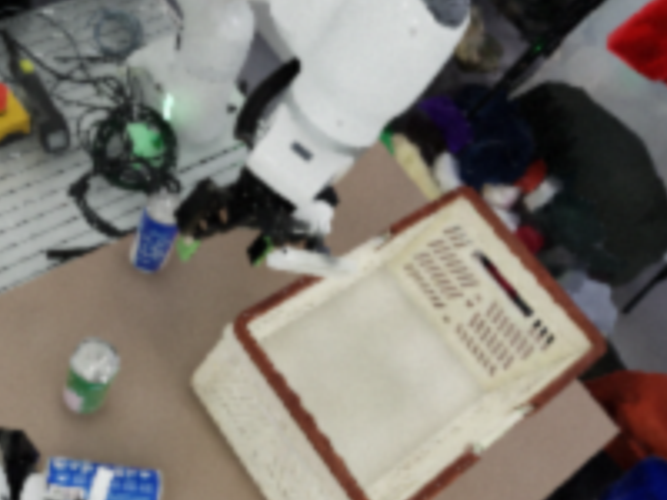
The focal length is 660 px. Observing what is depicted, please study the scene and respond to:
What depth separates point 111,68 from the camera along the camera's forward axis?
118.6cm

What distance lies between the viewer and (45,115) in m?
1.033

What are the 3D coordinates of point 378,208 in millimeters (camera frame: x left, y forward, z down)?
(-58, 1111, -64)

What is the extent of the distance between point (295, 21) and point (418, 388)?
57.9 cm

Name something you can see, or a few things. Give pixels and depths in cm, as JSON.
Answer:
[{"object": "emergency stop button", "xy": [11, 121], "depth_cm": 99.3}, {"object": "cream shopping basket", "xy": [318, 445], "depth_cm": 64.9}]

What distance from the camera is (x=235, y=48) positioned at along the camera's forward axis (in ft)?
3.348

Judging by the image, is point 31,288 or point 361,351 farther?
point 361,351

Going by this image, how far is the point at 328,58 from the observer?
54.0 centimetres

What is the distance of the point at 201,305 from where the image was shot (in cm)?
89.8

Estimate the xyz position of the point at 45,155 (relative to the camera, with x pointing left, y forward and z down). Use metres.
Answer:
(0.489, 1.051, -0.164)

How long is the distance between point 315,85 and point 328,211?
0.371ft

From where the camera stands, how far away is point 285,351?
0.911m

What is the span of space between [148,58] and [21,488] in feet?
2.829

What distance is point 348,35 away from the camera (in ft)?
1.728

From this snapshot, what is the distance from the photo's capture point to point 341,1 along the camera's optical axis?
1.778 feet

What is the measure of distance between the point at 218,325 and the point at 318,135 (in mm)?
409
